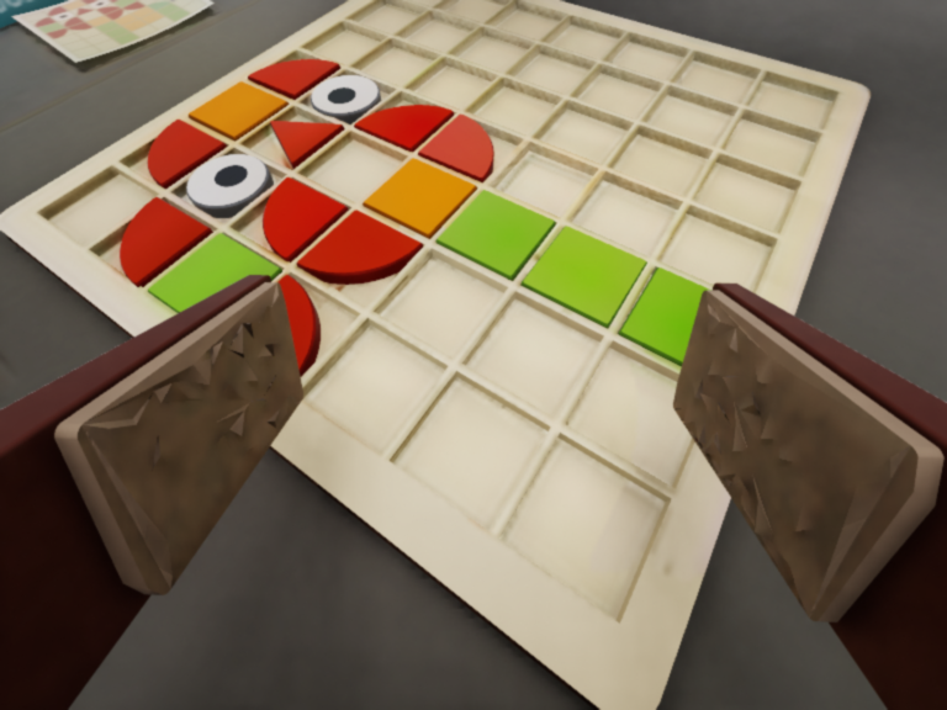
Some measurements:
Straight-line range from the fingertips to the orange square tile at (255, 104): 15.1 cm.
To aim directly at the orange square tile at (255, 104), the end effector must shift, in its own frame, up.
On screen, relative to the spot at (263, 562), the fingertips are higher.
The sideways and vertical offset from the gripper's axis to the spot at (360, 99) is 4.9 cm left and 4.2 cm up.
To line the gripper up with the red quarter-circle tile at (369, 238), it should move 3.5 cm left and 0.4 cm up.
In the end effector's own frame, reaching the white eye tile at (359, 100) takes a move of 4.9 cm left, 4.2 cm up and 11.9 cm forward.
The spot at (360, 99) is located 13.6 cm from the end effector's fingertips.
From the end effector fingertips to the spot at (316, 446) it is 4.9 cm.
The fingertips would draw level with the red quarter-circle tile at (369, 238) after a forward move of 6.0 cm.
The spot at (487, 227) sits 6.5 cm from the gripper's fingertips.
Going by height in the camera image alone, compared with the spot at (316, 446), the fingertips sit higher.
